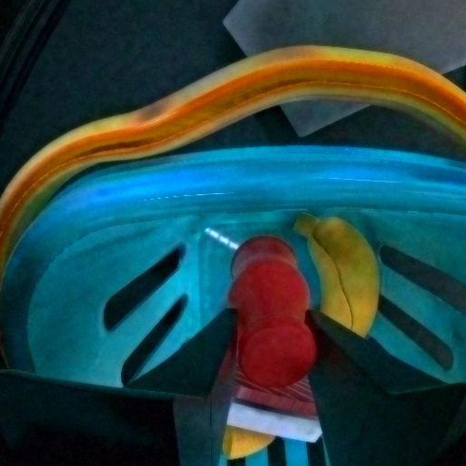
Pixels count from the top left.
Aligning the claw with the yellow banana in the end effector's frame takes 4.1 centimeters to the right and 0.5 centimeters up.
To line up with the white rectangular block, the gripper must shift right.
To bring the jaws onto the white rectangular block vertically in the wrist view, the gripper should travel 12.0 centimeters down.
